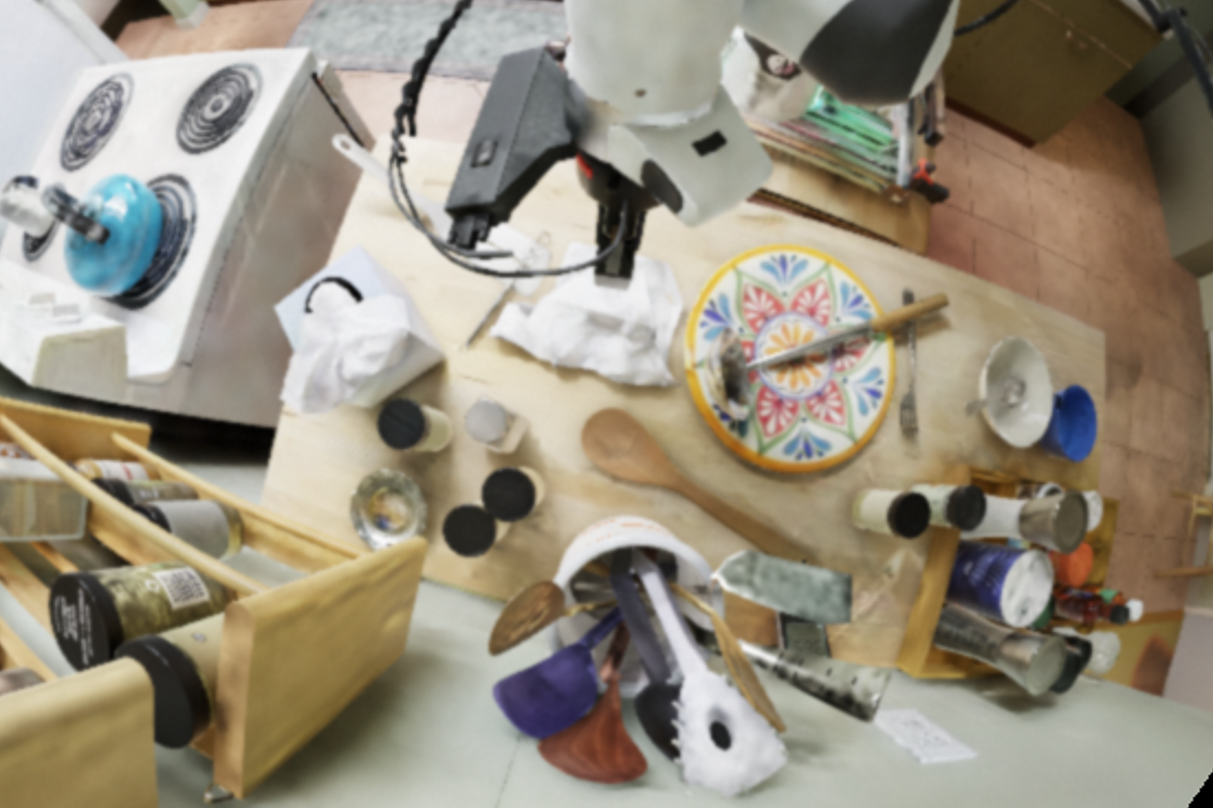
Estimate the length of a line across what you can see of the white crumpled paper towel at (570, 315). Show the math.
Physical size ≈ 19.9 cm
Endpoints: (502, 312), (678, 322)
Apparent size = √((678 - 502)² + (322 - 312)²) = 176 px
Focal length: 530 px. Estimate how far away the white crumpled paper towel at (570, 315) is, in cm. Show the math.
Distance = focal length × physical size / apparent size = 530 × 19.9 / 176 = 59.9 cm
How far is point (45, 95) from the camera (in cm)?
73.1
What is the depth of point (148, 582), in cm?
17.8
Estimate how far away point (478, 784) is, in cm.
21.3
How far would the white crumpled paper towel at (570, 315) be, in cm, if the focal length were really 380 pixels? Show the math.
Distance = focal length × physical size / apparent size = 380 × 19.9 / 176 = 43.0 cm
